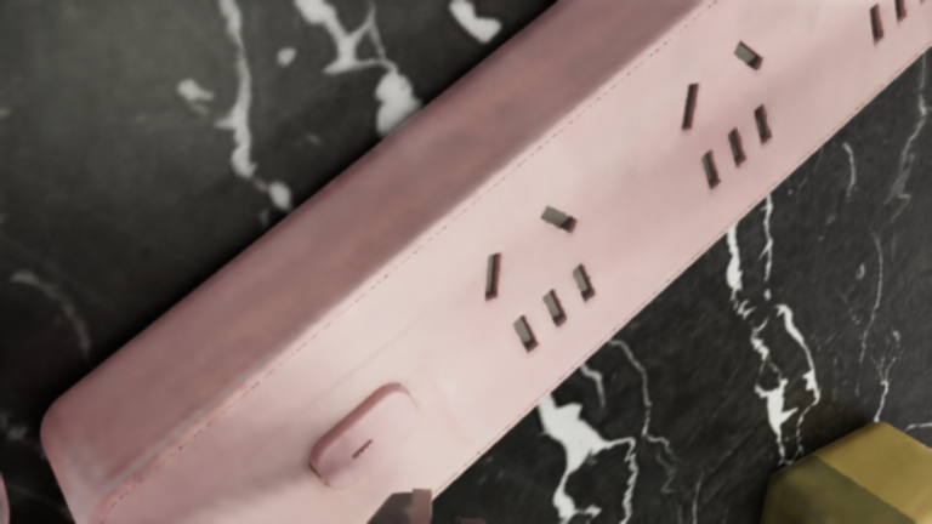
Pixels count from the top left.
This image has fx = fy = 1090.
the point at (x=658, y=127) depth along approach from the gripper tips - 5.7 cm.
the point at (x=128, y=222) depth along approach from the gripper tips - 3.6 cm.
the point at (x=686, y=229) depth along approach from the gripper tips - 5.7 cm.
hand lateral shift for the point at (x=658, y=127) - 3.5 cm to the right.
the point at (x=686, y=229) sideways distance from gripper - 4.2 cm to the right.
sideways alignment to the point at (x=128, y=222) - 4.3 cm to the left.
